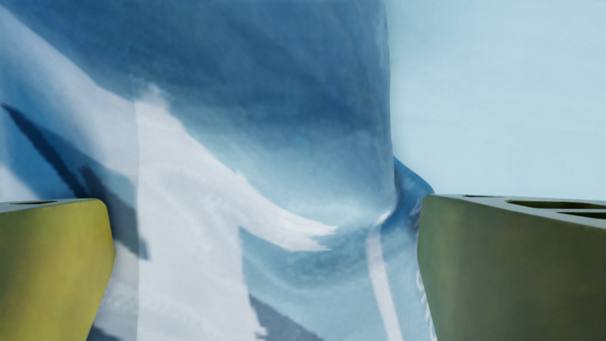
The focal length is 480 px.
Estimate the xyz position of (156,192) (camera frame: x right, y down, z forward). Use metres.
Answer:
(-0.027, 0.004, 0.088)

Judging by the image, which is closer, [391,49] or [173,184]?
[173,184]

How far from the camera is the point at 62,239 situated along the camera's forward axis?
7.2cm

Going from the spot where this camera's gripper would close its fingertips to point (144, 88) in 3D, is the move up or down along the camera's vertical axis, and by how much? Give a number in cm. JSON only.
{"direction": "up", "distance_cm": 2.5}

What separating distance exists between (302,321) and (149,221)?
0.034 m

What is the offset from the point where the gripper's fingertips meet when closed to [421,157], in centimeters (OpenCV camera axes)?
(3.8, -1.4, 3.8)

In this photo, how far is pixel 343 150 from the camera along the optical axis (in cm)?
9.0

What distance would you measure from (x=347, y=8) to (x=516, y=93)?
0.217 feet

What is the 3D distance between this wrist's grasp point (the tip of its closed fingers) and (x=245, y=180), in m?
0.009

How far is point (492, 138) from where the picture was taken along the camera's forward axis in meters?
0.132

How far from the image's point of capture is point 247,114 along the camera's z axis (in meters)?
0.087

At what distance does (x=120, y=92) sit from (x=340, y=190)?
45 millimetres

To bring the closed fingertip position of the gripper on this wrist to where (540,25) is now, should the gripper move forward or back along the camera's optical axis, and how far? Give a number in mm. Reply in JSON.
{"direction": "forward", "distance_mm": 41}

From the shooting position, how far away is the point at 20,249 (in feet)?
0.202

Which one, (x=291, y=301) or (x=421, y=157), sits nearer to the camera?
(x=291, y=301)

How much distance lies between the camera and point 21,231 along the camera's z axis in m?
0.062

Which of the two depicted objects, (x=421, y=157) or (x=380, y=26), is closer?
(x=380, y=26)

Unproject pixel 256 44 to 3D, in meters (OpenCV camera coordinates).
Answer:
(-0.008, -0.023, 0.086)

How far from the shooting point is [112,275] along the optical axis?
91 millimetres

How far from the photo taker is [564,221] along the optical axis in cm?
4.2

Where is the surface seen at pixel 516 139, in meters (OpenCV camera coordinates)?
(0.060, -0.009, 0.134)

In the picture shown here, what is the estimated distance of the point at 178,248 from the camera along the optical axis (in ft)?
0.287
